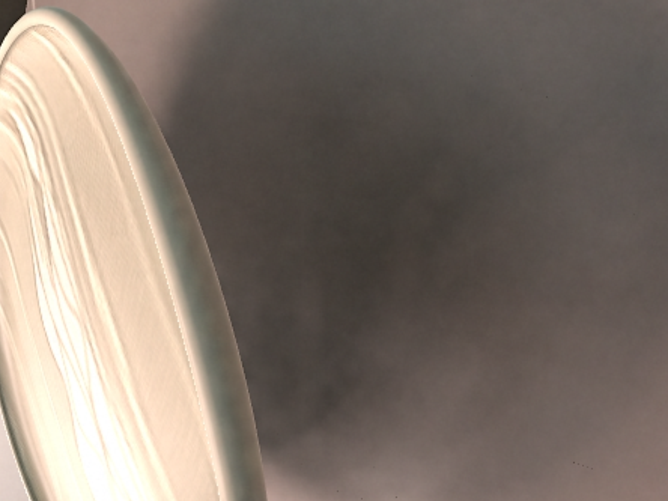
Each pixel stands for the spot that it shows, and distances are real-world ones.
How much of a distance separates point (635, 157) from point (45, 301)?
0.541ft

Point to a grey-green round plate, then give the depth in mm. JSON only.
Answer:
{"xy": [136, 393], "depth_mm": 97}

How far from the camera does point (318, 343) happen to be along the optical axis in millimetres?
160

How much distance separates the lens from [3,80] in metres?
0.132

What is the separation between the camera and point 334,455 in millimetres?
161

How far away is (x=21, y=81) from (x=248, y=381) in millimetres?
130

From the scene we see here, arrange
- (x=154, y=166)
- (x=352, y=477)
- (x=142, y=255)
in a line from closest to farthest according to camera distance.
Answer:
(x=154, y=166), (x=142, y=255), (x=352, y=477)

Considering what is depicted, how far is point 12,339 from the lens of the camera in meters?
0.186

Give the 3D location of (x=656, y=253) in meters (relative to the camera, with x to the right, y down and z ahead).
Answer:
(0.072, 0.002, 0.098)

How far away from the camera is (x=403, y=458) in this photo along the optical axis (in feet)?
0.473

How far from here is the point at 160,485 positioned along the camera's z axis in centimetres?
9.6

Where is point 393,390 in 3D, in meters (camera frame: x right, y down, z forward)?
(0.018, 0.041, 0.144)

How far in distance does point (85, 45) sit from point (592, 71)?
0.342 feet

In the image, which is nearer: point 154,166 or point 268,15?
point 154,166

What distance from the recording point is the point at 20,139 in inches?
5.58

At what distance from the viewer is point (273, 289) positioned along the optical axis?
169mm

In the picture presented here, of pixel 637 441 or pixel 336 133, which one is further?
pixel 336 133

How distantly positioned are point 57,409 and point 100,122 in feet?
0.355
